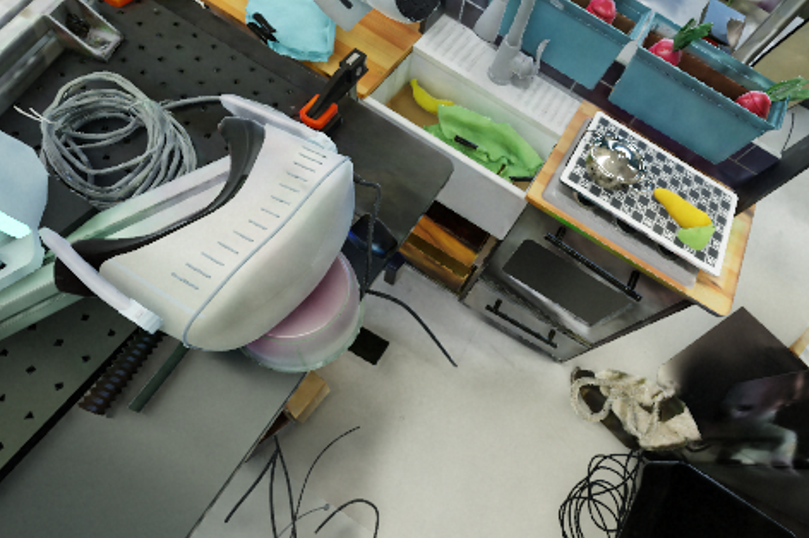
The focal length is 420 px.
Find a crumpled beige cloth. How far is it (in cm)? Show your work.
Location: (659, 429)
Opposite edges: (572, 371), (686, 445)
Apparent size = √((686 − 572)² + (445 − 371)²) = 136 px
Actual size ≈ 37.8 cm
Distance = focal length × actual size / apparent size = 420 × 37.8 / 136 = 116.7 cm
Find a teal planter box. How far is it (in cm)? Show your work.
Location: (707, 74)
Opposite edges: (632, 56), (762, 133)
Apparent size = √((762 − 632)² + (133 − 56)²) = 151 px
Actual size ≈ 24.4 cm
Distance = focal length × actual size / apparent size = 420 × 24.4 / 151 = 67.9 cm
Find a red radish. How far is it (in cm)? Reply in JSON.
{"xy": [667, 52], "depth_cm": 66.8}
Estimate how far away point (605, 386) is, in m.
1.19
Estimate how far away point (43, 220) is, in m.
0.33
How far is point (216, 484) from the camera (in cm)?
33.8
